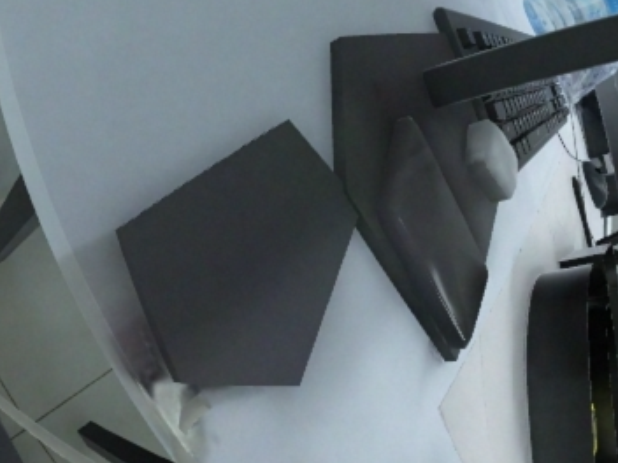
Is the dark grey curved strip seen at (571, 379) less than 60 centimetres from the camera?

yep

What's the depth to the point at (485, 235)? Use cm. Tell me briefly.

Somewhere near 27.7 centimetres.

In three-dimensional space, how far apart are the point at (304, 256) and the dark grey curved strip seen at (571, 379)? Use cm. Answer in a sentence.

The distance is about 23.8 centimetres.

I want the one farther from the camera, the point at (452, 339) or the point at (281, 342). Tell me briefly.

the point at (452, 339)

